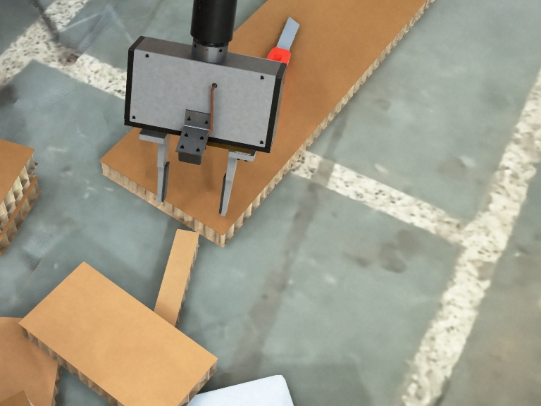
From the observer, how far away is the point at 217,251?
968 millimetres

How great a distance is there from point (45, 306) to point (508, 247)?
0.54 m

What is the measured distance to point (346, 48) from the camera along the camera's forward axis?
3.747 ft

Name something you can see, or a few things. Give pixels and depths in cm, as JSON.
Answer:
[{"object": "brown cardboard block", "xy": [106, 360], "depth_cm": 82.3}, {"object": "narrow brown cardboard offcut", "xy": [177, 263], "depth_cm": 92.5}, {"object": "red utility knife", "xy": [280, 55], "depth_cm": 110.4}]

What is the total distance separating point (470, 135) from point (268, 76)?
390mm

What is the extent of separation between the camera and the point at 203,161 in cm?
101.1

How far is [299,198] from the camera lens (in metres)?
1.02

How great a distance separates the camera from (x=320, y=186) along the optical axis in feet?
3.39

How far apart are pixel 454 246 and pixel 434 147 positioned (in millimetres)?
151

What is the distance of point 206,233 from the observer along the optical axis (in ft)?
3.19

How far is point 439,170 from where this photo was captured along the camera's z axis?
1.06 meters

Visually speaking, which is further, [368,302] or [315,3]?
[315,3]

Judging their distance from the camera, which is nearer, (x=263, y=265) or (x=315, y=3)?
(x=263, y=265)

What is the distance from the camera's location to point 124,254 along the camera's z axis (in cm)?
95.6

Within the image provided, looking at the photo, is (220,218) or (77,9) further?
(77,9)

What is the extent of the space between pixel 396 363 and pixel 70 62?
0.58m

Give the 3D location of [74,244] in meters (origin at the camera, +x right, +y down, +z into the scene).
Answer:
(-0.223, 0.047, 0.959)

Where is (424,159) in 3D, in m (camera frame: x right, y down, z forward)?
(0.196, -0.055, 1.072)
